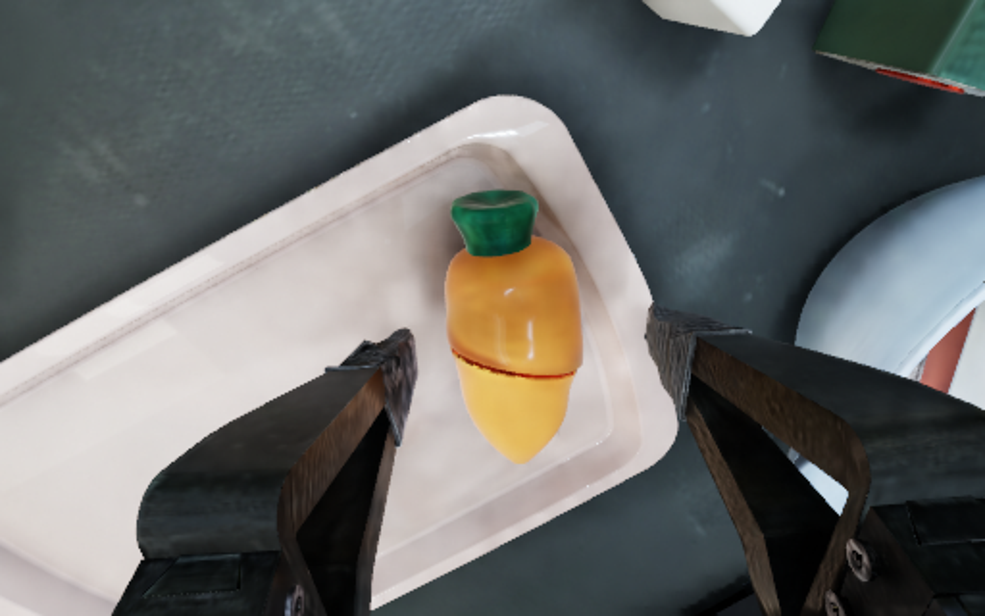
right of the claw: the point at column 899, row 237?

yes

Looking at the image, how far left or right of the fingertips is the point at column 624, row 216?

right by 29 millimeters

I need the approach-axis distance from the fingertips to the point at column 899, row 237.

approximately 14 millimeters

Robot, how far forward along the approach axis is the point at column 624, row 216 from your fingertips?

approximately 26 millimeters

Check whether the end effector's approach axis comes within 40 millimeters of the point at column 551, row 237.

yes

From this vantage point, how far off is the point at column 551, row 237?

approximately 151 millimeters

